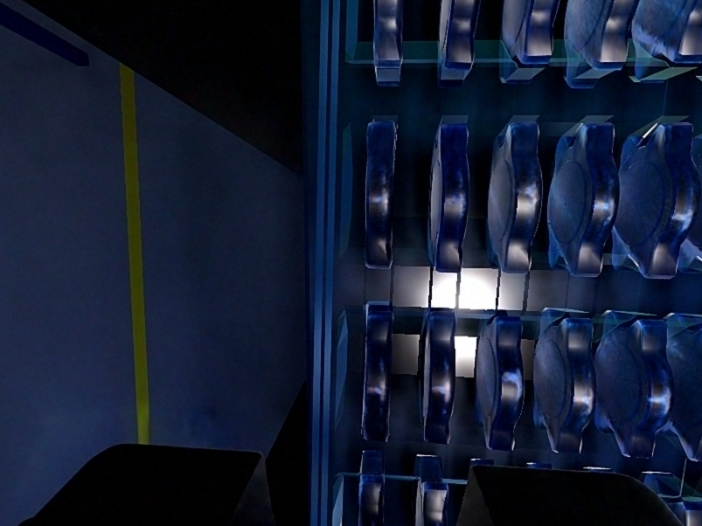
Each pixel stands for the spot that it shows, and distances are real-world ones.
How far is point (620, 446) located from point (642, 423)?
0.014 metres

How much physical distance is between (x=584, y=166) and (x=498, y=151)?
26mm

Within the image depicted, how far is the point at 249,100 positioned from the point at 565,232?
1.181ft

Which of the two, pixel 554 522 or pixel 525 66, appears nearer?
pixel 554 522

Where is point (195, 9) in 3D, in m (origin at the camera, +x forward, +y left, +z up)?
(0.243, 0.089, 0.145)

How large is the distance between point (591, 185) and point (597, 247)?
1.9 cm

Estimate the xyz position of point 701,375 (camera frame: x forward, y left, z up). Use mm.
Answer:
(122, -108, -35)

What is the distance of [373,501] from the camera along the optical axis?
5.20 inches

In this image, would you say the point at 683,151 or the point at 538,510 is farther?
the point at 683,151

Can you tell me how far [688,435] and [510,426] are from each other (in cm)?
5.8

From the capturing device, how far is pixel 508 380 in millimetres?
120

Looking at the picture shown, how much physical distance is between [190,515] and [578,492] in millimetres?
39

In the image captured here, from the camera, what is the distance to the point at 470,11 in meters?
0.115

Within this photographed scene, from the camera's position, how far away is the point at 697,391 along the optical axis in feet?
0.403

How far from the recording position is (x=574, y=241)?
123 mm

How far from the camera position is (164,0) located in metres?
0.233

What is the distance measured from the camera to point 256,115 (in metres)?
0.463

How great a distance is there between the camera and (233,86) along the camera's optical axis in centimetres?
36.8

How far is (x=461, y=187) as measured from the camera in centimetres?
11.6

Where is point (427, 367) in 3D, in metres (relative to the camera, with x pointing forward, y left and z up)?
(0.126, -0.024, -0.033)

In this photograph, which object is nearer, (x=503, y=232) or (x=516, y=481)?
(x=516, y=481)
